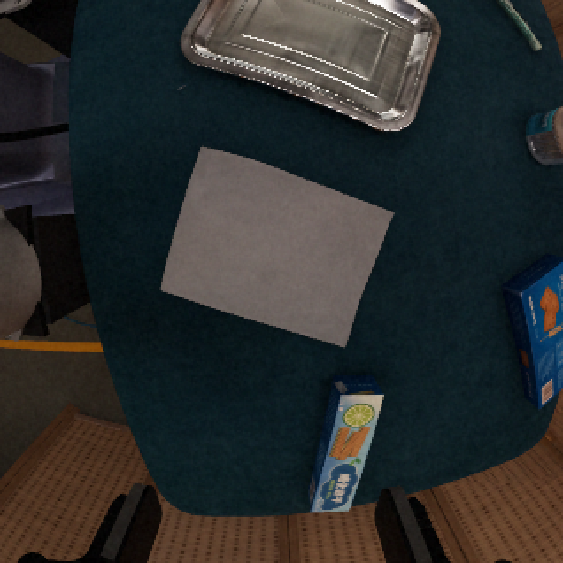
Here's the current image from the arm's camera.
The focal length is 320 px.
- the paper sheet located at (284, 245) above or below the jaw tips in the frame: above
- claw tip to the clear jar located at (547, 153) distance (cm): 44.5
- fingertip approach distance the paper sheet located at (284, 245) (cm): 23.7
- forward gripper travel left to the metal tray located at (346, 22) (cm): 23.9
